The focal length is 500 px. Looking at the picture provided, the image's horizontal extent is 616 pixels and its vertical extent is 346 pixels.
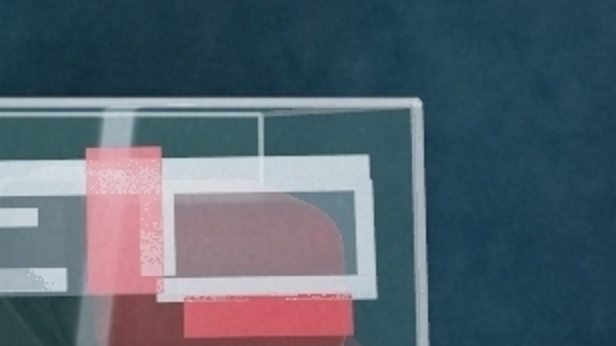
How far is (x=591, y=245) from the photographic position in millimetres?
184

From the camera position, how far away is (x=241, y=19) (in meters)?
0.143

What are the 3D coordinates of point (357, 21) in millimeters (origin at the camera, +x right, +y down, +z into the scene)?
(10, -45, 155)

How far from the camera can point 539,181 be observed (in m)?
0.177

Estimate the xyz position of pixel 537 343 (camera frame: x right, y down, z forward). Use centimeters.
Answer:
(5.5, 4.4, 18.1)

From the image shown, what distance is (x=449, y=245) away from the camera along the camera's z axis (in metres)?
0.170

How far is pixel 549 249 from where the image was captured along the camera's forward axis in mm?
180

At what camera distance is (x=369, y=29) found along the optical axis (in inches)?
6.14

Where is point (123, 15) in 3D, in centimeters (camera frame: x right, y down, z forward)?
(-5.3, -4.5, 13.0)

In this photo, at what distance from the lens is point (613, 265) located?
186mm

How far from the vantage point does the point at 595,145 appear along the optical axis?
0.182 meters

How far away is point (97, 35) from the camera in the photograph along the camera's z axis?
128mm
